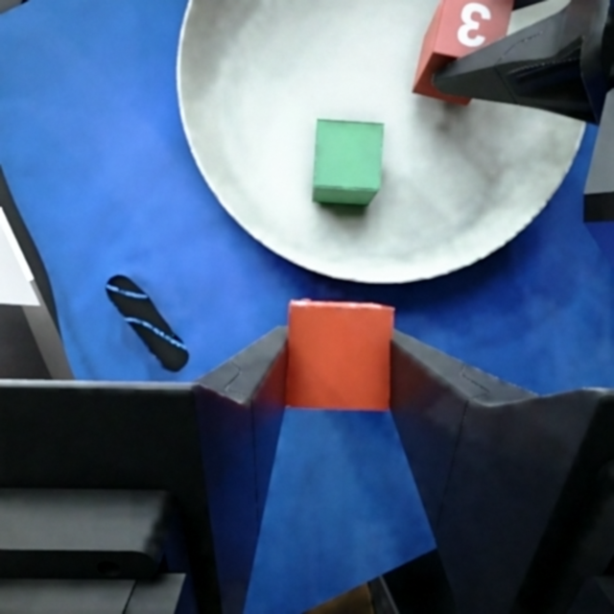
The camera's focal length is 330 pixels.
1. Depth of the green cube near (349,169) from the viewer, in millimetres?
approximately 155 millimetres
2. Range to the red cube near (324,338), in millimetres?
approximately 94 millimetres
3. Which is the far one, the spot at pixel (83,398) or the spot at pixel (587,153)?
the spot at pixel (587,153)
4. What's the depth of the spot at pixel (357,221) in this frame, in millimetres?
approximately 182 millimetres
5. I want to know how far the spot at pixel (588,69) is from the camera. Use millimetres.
approximately 92 millimetres
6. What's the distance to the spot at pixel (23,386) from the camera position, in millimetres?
approximately 35 millimetres
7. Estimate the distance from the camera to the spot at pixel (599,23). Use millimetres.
approximately 87 millimetres
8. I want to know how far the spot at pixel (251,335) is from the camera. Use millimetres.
approximately 187 millimetres
